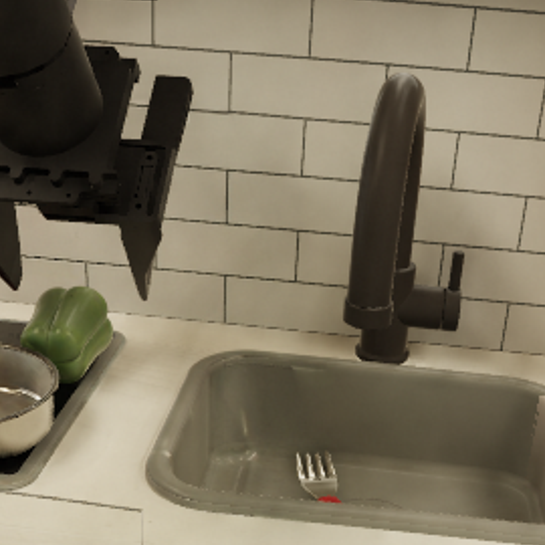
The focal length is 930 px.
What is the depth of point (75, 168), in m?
0.459
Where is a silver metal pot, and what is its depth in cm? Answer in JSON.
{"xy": [11, 388], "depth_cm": 54.1}
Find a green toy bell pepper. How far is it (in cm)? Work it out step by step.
Pixel: (87, 330)
Opposite edges: (38, 297), (96, 355)
Size in the image = √((96 − 38)² + (355 − 297)²) = 82 px
Actual size ≈ 5.0 cm
Distance = focal length × actual size / size in the image = 930 × 5.0 / 82 = 56.7 cm
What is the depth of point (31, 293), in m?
0.672
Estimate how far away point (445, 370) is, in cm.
61.1
